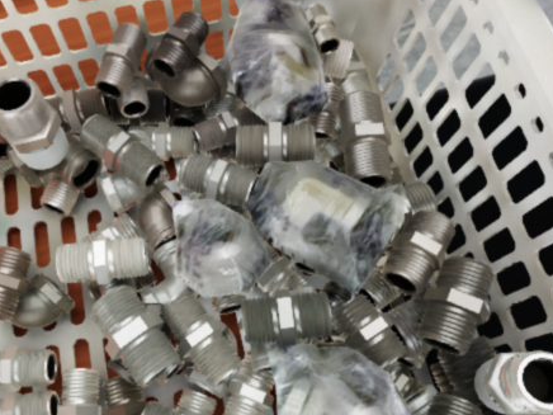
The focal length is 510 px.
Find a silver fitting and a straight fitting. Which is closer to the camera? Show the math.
Silver fitting: at (4, 373), depth: about 26.7 cm
Straight fitting: at (124, 307), depth: about 22.5 cm
Compare the depths: 22.5 < 26.7
Answer: straight fitting
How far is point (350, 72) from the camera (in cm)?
31.4
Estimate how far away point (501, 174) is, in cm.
22.3
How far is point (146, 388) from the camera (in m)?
0.279
